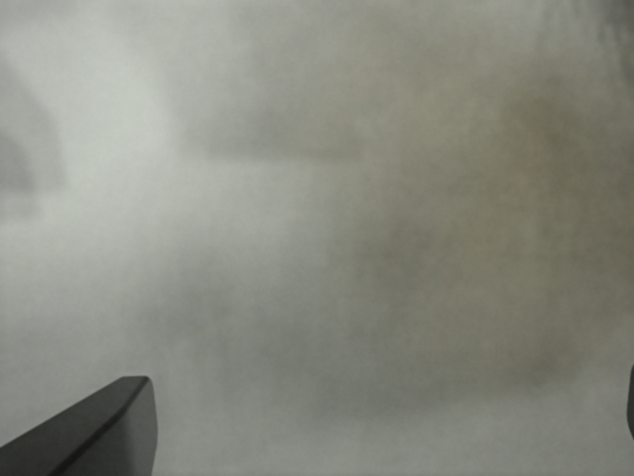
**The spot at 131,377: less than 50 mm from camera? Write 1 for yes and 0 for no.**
0

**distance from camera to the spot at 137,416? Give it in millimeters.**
~97 mm

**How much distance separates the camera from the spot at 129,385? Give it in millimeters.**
~100 mm

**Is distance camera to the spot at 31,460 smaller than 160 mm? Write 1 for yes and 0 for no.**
1

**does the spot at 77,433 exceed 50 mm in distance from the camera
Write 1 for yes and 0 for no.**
1

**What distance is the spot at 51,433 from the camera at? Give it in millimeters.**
~84 mm

